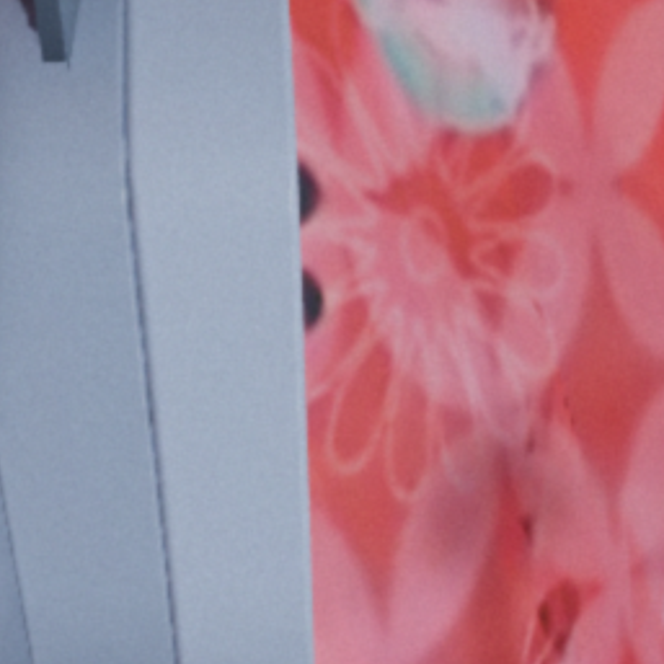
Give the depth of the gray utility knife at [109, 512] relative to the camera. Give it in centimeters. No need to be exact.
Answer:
3
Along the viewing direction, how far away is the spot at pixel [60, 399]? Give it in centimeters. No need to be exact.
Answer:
3
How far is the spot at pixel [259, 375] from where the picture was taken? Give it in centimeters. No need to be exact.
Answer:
3
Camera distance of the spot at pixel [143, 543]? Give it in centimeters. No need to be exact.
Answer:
3
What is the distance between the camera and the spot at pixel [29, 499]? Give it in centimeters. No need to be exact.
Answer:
3
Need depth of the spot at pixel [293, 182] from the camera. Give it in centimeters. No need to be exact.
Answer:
3
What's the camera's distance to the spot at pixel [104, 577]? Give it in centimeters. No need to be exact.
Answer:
4
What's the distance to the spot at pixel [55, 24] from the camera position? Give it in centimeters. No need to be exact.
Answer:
3
